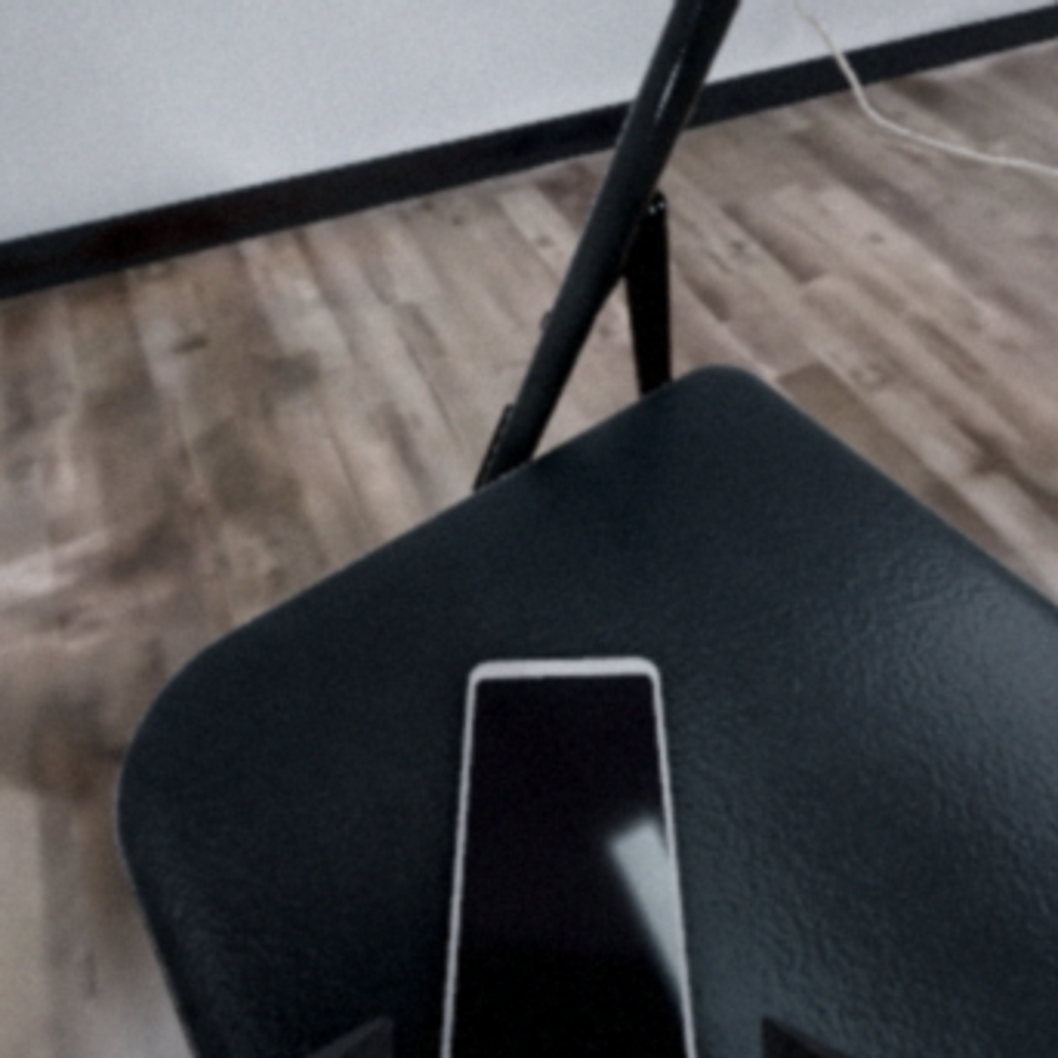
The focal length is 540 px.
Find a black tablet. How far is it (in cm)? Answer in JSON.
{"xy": [590, 892], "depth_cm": 18.7}
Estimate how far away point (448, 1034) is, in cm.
16.8
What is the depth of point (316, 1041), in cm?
17.0
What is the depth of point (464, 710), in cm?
22.1
